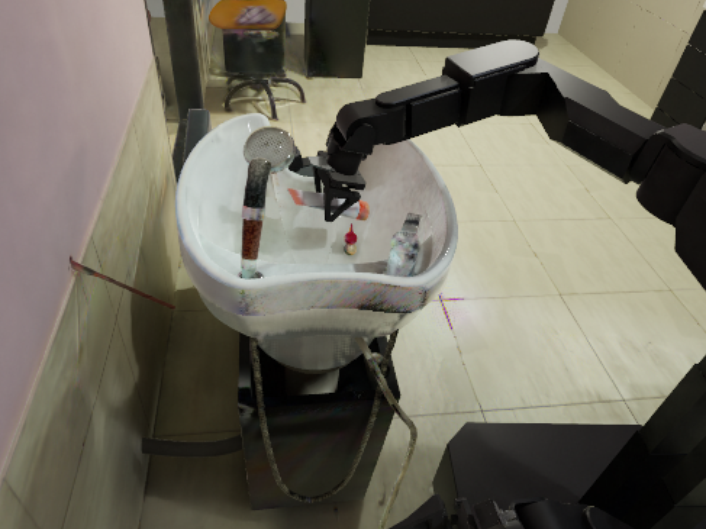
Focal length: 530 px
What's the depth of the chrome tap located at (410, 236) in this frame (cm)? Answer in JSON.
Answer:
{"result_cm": 77.1}
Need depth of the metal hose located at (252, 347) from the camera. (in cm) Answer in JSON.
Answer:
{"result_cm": 87.6}
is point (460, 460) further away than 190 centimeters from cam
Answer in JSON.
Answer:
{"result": false}
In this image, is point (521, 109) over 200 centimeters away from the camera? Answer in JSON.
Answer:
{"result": false}
